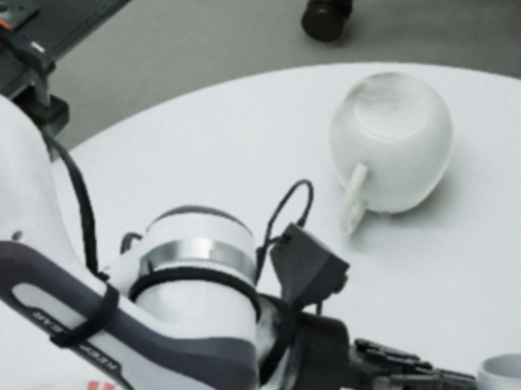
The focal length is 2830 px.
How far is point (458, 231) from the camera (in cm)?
260.3
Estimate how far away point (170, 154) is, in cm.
267.2
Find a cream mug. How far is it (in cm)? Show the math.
Location: (375, 169)
Opposite edges: (383, 72), (399, 212)
Apparent span = sqrt((399 - 383)**2 + (212 - 72)**2) = 141 px
True span ~ 13.0 cm
Distance from the camera = focal length * true span / apparent span = 2830 * 13.0 / 141 = 260.9 cm
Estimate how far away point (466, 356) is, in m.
2.531
